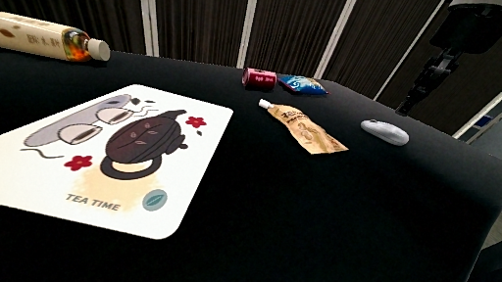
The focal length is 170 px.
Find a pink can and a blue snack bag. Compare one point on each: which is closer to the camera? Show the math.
Pink can: at (266, 81), depth: about 48.5 cm
Blue snack bag: at (300, 86), depth: about 55.7 cm
Depths: 48.5 < 55.7
Answer: pink can
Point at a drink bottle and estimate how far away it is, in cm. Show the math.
Position in the image: (19, 38)
Edges: (42, 55), (48, 21)
Size in pixels = sqrt((48 - 42)^2 + (55 - 21)^2) = 35 px
True size: about 6.7 cm
Depth = focal length * true size / size in pixels = 170 * 6.7 / 35 = 32.5 cm
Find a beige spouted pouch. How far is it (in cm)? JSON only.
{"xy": [300, 125], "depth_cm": 31.7}
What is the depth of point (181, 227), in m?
0.142
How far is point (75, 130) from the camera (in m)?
0.199
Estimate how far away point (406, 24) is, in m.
1.020
